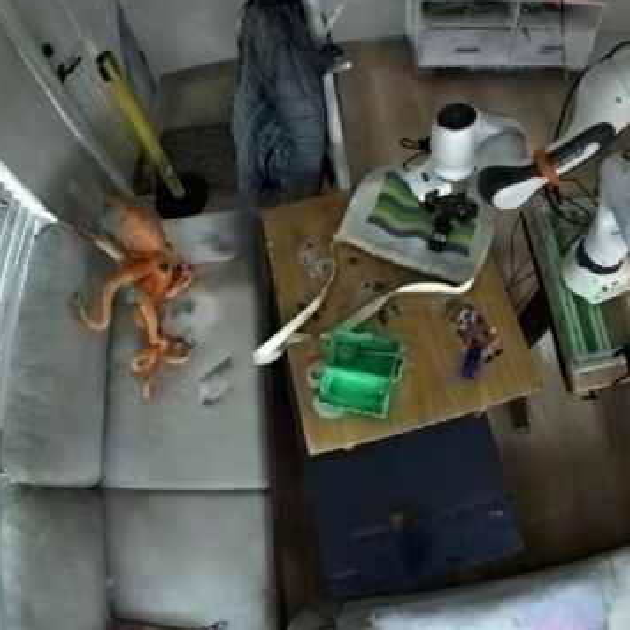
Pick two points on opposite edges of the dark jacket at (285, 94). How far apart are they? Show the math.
Real size ~ 21.7 cm
Edge pixels: (233, 92), (325, 97)
Size in pixels = sqrt((325 - 233)**2 + (97 - 92)**2) = 92 px
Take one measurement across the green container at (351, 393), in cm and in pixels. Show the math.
Real size ~ 15.9 cm
Edge pixels: (350, 410), (367, 332)
Size in pixels = sqrt((367 - 350)**2 + (410 - 332)**2) = 80 px
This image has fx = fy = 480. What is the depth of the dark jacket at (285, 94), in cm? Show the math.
Distance from the camera = focal length * real size / size in pixels = 480 * 21.7 / 92 = 113.2 cm
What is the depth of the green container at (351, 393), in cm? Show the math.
Distance from the camera = focal length * real size / size in pixels = 480 * 15.9 / 80 = 95.4 cm
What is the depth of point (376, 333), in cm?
100.5
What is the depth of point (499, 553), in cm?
118.7
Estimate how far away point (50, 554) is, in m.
1.03
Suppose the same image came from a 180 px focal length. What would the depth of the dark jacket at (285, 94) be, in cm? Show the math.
Distance from the camera = focal length * real size / size in pixels = 180 * 21.7 / 92 = 42.5 cm
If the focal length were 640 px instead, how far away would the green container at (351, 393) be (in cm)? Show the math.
Distance from the camera = focal length * real size / size in pixels = 640 * 15.9 / 80 = 127.2 cm
